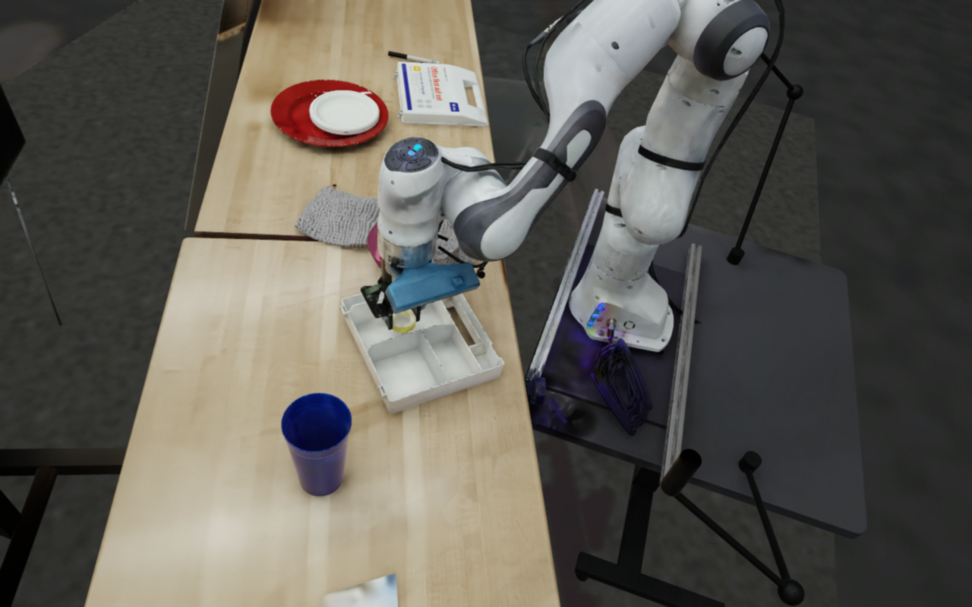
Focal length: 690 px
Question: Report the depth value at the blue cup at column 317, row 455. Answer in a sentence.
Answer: From where the picture was taken, the blue cup at column 317, row 455 is about 0.86m away.

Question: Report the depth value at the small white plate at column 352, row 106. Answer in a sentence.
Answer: From where the picture was taken, the small white plate at column 352, row 106 is about 1.58m away.

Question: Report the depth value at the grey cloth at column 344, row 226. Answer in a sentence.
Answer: From where the picture was taken, the grey cloth at column 344, row 226 is about 1.32m away.

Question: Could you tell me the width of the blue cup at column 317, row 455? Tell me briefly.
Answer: The blue cup at column 317, row 455 measures 0.08m across.

